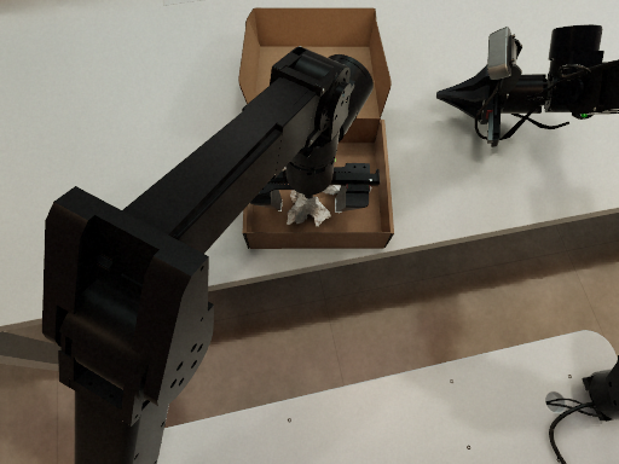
**Question:** In this picture, how far from the camera is the spot at pixel (543, 417)? Say it as you would aloud.
**Answer:** fifty-seven centimetres

**Question:** Is the camera more than 40 centimetres away from the crumpled white paper @ (299, 216)?
**Answer:** yes

**Question:** Which of the spot at pixel (0, 361) and the spot at pixel (12, 319) is the camera farther from?
**Answer:** the spot at pixel (0, 361)

**Question:** What's the camera depth reading for the spot at pixel (508, 398)? Say it as you would aloud.
**Answer:** fifty-eight centimetres

**Question:** Please report the distance between the lens and the spot at pixel (97, 175). Say it as you would aloud.
**Answer:** sixty-nine centimetres

**Question:** Under 36 centimetres from the camera, the spot at pixel (111, 242)?
**Answer:** yes

